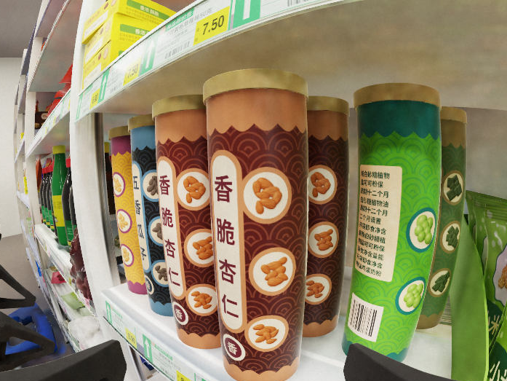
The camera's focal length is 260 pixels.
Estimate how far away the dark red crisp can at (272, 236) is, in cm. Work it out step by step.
Actual size ≈ 6.1 cm
Edge pixels: (212, 239), (307, 235)
Apparent size = sqrt((307 - 212)^2 + (239 - 235)^2) = 95 px
Distance = focal length * actual size / apparent size = 260 * 6.1 / 95 = 16.7 cm
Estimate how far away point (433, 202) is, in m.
0.147
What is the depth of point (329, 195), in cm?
20.6
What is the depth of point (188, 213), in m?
0.196
